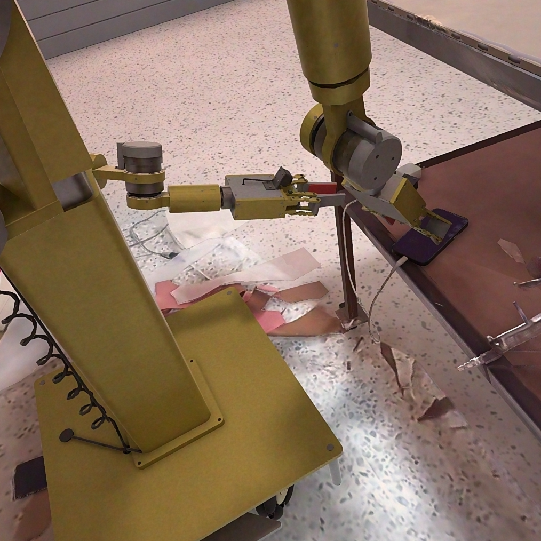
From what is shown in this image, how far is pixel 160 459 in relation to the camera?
2.896 ft

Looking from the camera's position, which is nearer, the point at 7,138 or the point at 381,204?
the point at 7,138

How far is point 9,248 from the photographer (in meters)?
0.554

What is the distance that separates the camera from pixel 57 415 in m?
0.997

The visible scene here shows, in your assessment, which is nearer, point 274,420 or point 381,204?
point 381,204

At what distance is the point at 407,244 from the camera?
0.869 meters

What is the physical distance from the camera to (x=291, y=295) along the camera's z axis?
1518 mm

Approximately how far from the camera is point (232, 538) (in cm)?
89.3

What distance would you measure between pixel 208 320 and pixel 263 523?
17.15 inches

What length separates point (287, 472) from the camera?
82.6 cm

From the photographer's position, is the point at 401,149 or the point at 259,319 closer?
the point at 401,149

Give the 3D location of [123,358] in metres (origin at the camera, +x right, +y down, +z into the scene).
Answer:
(-0.222, 0.132, 0.727)

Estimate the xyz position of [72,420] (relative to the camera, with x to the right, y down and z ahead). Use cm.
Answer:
(-40.4, 30.6, 98.2)

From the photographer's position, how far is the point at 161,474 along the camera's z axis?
86.4cm

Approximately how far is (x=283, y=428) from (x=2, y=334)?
119.6 cm

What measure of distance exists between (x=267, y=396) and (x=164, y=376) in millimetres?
237

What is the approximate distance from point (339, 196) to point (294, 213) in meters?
0.096

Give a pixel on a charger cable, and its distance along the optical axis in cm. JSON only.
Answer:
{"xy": [352, 286], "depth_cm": 105.2}
